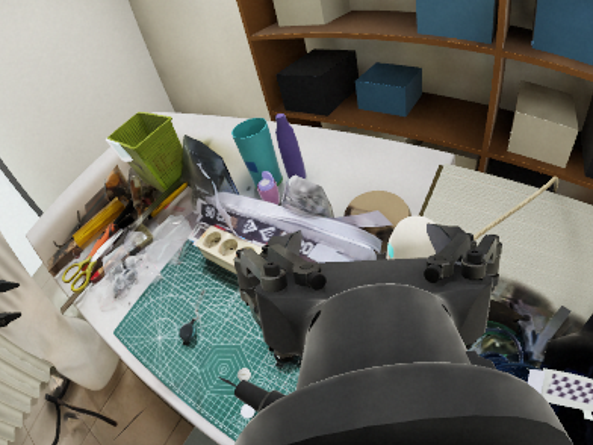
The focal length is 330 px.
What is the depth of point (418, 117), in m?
1.316
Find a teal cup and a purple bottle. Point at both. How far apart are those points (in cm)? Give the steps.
Teal cup: at (254, 147), depth ≈ 63.6 cm
Purple bottle: at (285, 147), depth ≈ 65.2 cm
Offset in the image plane ≈ 6.0 cm
Depth offset = 65.2 - 63.6 = 1.6 cm
Distance = √(offset in the image plane² + depth offset²) = √(6.0² + 1.6²) = 6.2 cm
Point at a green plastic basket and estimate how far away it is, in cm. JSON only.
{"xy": [153, 136], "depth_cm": 67.7}
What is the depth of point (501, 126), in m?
1.218
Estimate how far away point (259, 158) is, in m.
0.660
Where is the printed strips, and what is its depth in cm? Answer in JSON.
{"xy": [260, 238], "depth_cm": 59.7}
